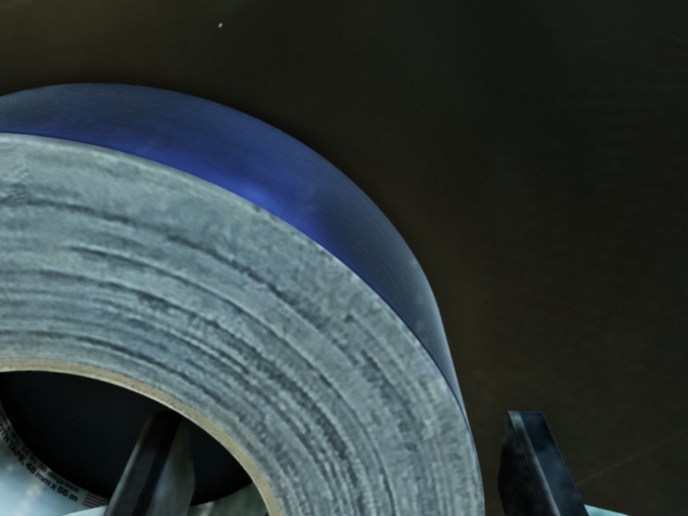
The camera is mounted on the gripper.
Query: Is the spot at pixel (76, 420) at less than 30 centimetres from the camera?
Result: yep
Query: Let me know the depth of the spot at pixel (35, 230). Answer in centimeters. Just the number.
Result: 9.5
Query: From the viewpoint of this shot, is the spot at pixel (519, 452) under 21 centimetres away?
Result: yep
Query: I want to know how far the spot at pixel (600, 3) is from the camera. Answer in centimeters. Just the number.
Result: 12.6
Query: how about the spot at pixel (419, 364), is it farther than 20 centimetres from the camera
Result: nope
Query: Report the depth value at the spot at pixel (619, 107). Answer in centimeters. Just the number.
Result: 13.4
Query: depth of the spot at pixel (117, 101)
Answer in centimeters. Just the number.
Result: 11.6
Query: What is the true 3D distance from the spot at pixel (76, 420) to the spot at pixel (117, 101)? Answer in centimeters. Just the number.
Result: 9.3
